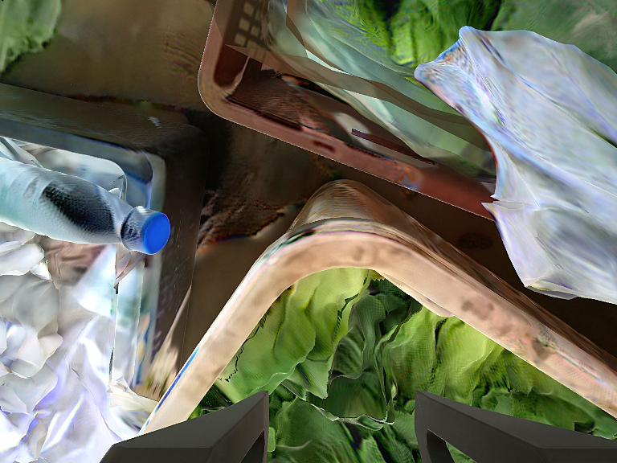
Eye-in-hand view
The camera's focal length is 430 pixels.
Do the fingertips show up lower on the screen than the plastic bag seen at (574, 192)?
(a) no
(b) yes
b
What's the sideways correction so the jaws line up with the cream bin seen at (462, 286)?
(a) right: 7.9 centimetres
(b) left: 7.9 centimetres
a
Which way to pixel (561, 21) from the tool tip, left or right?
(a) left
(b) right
b
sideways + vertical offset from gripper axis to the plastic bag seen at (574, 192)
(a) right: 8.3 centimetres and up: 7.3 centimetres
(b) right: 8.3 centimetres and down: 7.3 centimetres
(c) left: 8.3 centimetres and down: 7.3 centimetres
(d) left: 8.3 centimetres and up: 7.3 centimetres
a
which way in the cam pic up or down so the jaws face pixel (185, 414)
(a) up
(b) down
b
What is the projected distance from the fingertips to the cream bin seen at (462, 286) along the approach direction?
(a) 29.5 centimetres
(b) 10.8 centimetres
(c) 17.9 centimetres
b
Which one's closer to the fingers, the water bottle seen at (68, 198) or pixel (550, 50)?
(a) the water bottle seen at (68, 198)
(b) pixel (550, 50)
b
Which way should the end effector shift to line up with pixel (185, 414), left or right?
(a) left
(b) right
a
